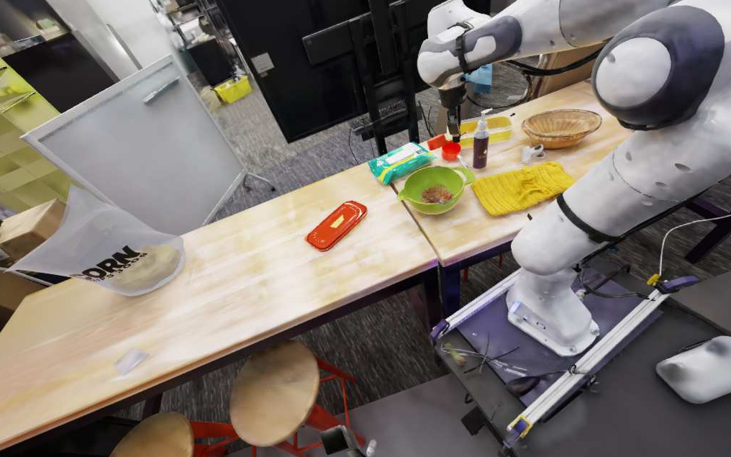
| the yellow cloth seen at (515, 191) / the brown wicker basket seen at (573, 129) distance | 38.4 centimetres. |
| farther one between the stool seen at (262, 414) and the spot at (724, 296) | The spot at (724, 296). |
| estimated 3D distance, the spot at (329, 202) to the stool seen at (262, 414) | 77.1 centimetres. |
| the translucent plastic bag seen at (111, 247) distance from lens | 82.8 centimetres. |
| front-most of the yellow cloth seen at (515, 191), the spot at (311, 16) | The yellow cloth seen at (515, 191). |
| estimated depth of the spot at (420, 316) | 136.1 centimetres. |
